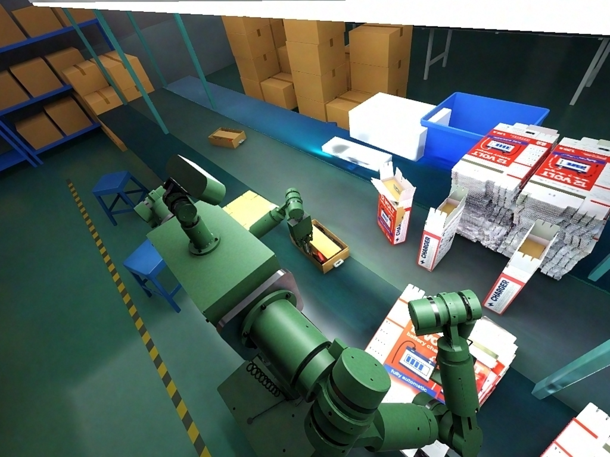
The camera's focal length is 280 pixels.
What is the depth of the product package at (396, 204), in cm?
130.1
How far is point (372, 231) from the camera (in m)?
1.418
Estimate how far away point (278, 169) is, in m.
1.921
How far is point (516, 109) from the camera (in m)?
1.564
